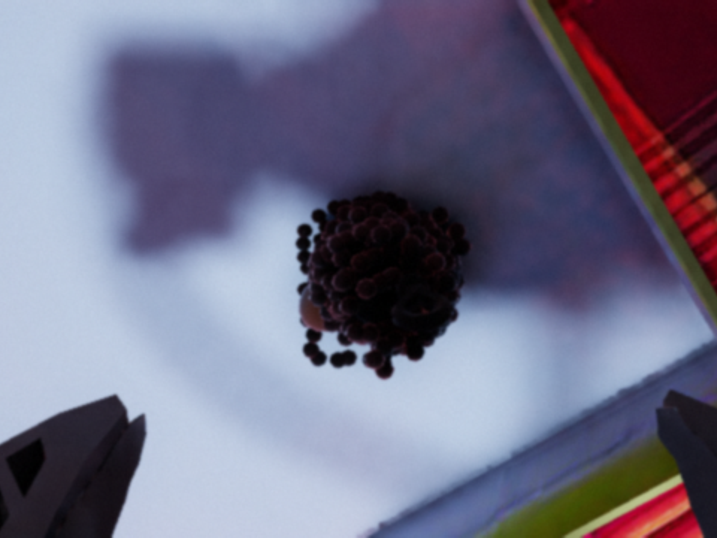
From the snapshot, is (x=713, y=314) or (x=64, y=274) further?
(x=64, y=274)

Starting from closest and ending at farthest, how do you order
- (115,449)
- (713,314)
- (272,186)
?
1. (115,449)
2. (713,314)
3. (272,186)

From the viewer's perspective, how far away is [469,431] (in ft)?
0.77

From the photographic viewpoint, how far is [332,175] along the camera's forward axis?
0.21m

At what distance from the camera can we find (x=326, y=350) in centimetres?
22.6

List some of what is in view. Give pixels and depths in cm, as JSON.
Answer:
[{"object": "dark beaded accessory", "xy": [390, 290], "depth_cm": 20.2}]

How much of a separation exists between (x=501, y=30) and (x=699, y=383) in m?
0.08

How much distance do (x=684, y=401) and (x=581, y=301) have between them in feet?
0.20

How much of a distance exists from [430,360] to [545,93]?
0.196 ft

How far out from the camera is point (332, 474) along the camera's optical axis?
0.24 meters

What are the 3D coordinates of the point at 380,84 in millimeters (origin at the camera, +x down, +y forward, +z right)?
(-34, 204, 4)

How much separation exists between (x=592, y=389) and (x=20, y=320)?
11.9cm

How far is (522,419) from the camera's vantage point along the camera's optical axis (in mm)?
233

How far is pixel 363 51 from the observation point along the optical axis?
0.20 meters

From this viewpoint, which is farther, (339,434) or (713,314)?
(339,434)

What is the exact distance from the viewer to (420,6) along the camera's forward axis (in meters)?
0.20

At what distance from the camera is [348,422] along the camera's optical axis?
0.23m

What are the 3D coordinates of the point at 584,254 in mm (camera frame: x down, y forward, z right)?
(-3, 217, 45)
